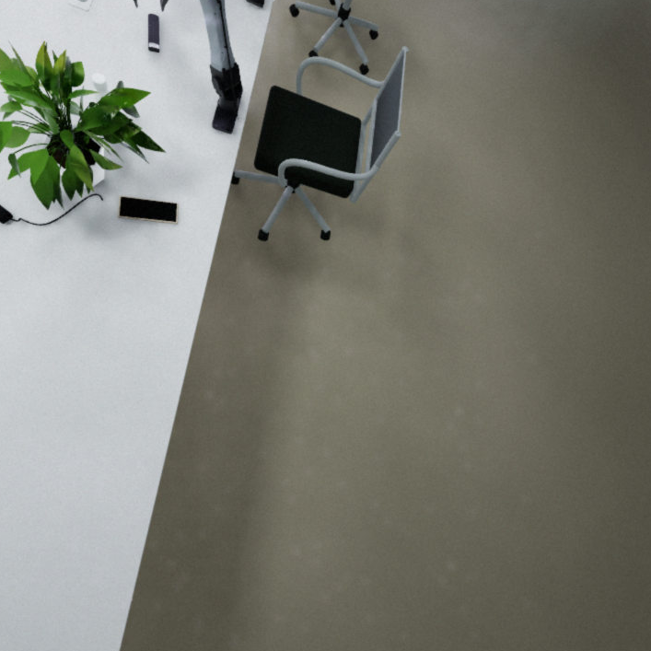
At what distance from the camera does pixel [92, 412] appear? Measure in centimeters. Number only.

101

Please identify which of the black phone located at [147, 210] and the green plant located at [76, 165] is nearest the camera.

green plant

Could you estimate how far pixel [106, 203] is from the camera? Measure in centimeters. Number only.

117

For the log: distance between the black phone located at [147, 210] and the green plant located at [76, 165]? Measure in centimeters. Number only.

26

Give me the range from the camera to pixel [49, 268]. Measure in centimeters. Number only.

107

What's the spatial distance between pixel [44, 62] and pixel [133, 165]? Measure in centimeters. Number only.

32

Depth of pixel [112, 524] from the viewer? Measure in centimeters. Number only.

96

